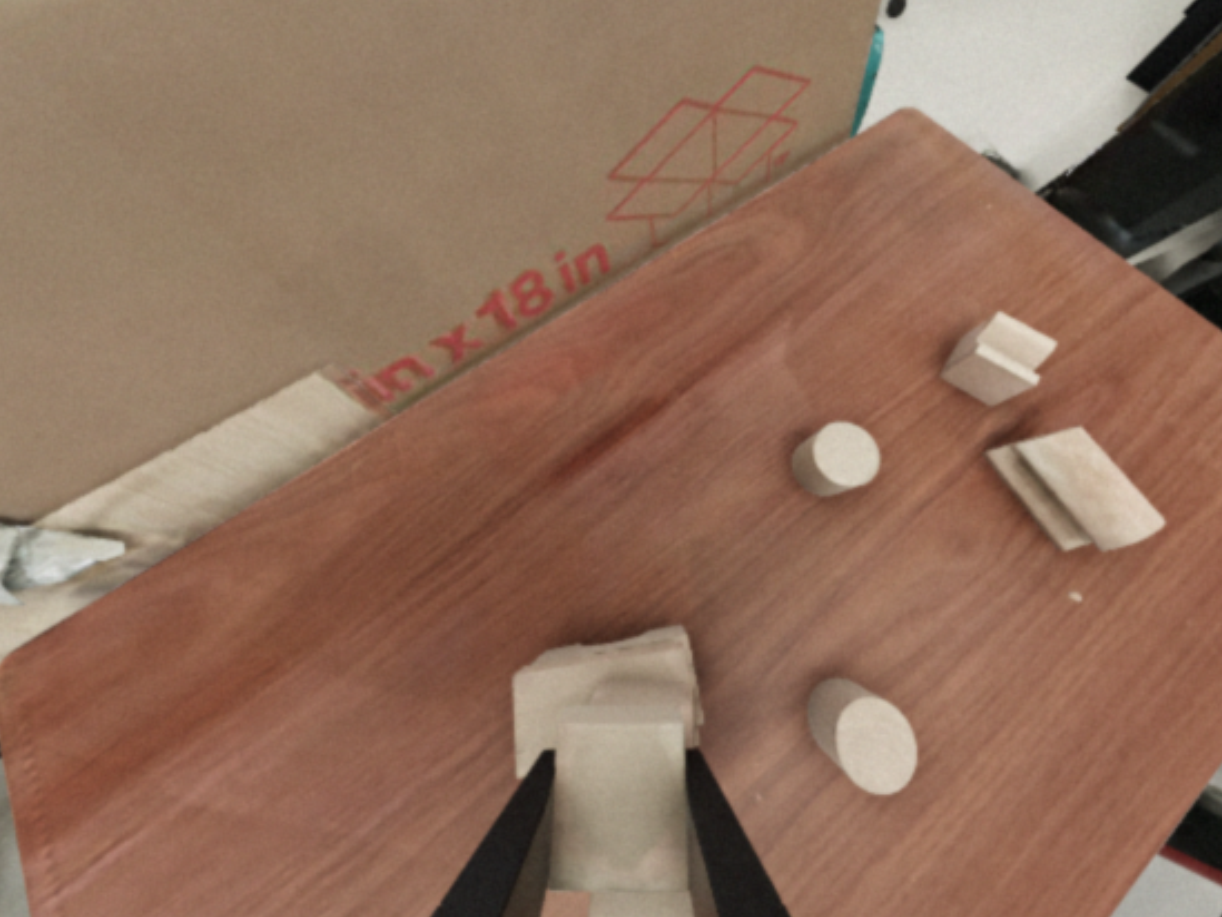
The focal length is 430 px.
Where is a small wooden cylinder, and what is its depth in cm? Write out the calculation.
Pixel: (880, 755)
Opposite edges: (834, 762), (892, 704)
Span in the image = sqrt((892 - 834)^2 + (762 - 704)^2) = 82 px
True span ≈ 2.9 cm
Distance from the camera = focal length * true span / span in the image = 430 * 2.9 / 82 = 15.2 cm
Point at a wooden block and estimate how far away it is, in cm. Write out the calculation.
Pixel: (628, 831)
Opposite edges: (554, 799), (685, 799)
Span in the image = 685 - 554 = 131 px
True span ≈ 2.9 cm
Distance from the camera = focal length * true span / span in the image = 430 * 2.9 / 131 = 9.5 cm
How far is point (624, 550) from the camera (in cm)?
20.4
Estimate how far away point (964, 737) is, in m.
0.178
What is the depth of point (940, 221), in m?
0.272
